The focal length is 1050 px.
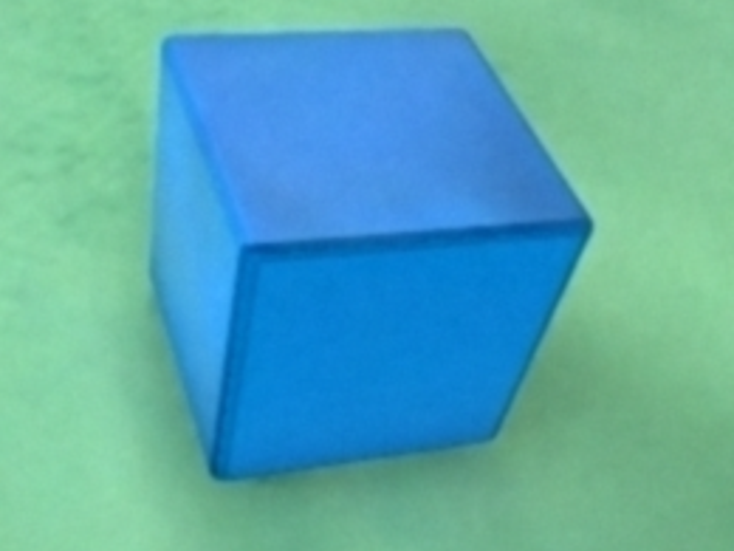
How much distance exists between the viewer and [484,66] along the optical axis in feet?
0.326

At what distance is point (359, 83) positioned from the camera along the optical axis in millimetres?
93

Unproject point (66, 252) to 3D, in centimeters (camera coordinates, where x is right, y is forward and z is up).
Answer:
(-3.2, 11.2, 0.2)

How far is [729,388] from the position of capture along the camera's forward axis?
0.117m

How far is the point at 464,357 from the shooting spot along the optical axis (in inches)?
3.62

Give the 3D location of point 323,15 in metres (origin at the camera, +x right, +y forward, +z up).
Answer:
(-0.007, 0.158, 0.037)

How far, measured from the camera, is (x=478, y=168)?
0.288 feet

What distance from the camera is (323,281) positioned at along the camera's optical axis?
7.9cm

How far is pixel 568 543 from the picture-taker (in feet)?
0.318

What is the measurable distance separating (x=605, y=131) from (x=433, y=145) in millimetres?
68

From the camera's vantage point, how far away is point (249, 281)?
77 mm

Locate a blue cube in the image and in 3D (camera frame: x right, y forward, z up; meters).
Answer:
(424, 286), at (0.005, 0.084, -0.001)

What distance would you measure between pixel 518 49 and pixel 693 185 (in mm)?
35
